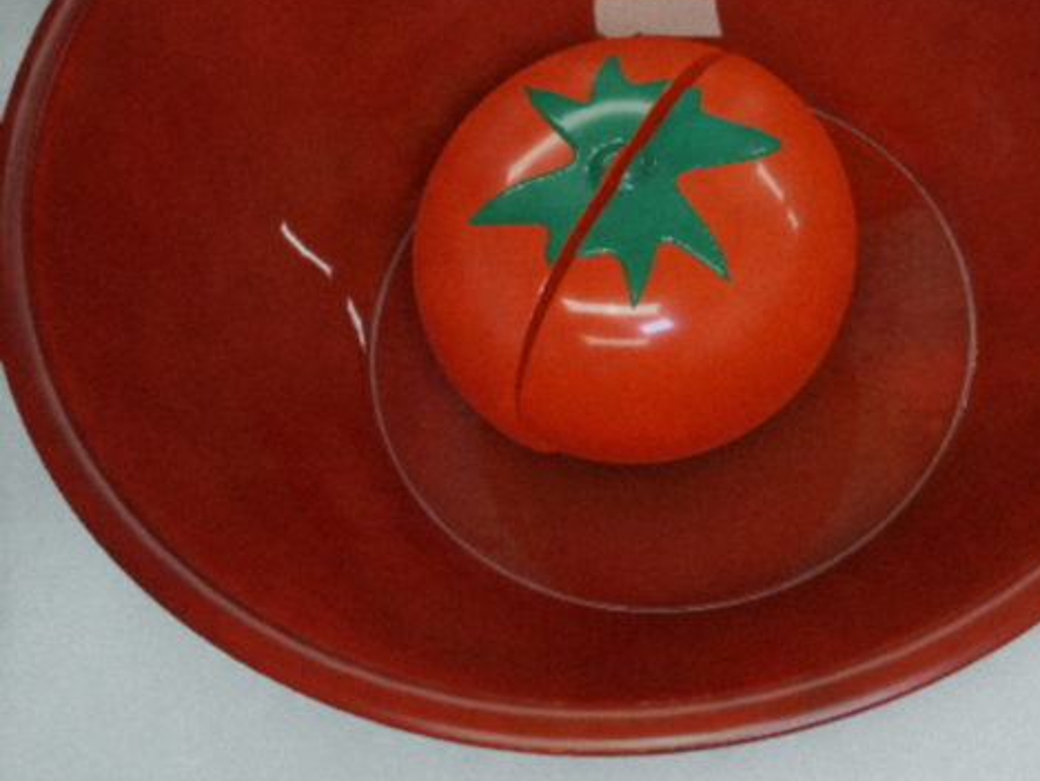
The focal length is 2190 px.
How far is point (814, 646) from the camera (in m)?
0.280
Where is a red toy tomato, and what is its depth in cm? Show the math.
Position in the image: (752, 287)
Edges: (603, 461), (815, 115)
Size in pixels = sqrt((815 - 603)^2 + (461 - 115)^2) = 406 px
True size ≈ 5.3 cm
Depth = focal length * true size / size in pixels = 2190 * 5.3 / 406 = 28.6 cm
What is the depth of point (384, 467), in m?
0.309
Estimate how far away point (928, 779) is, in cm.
28.7
